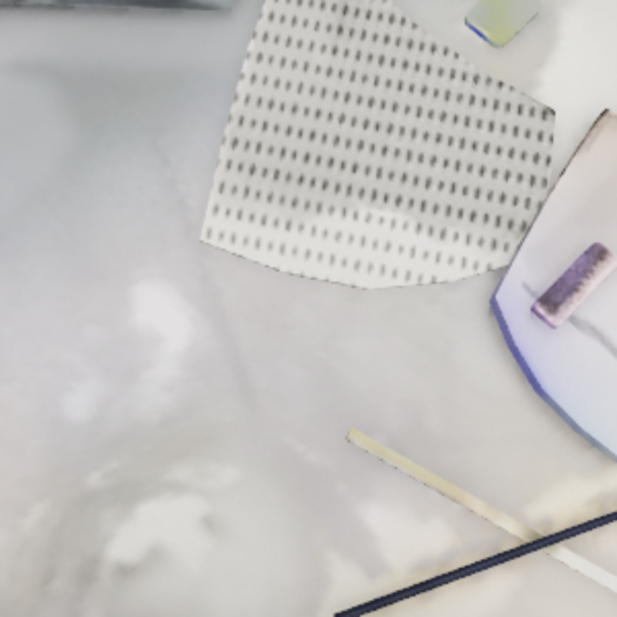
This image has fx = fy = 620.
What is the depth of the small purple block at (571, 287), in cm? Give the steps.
Physical size: about 4.0 cm
Edges: (541, 319), (609, 250)
Size in pixels = sqrt((609 - 541)^2 + (319 - 250)^2) = 97 px
Depth = focal length * physical size / size in pixels = 620 * 4.0 / 97 = 25.6 cm
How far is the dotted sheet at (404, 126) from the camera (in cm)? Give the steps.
Physical size: about 13.8 cm
Edges: (243, 66), (548, 180)
Size in pixels = sqrt((548 - 243)^2 + (180 - 66)^2) = 326 px
Depth = focal length * physical size / size in pixels = 620 * 13.8 / 326 = 26.2 cm
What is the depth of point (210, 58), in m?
0.272
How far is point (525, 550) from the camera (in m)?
0.224
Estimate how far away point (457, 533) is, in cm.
23.1
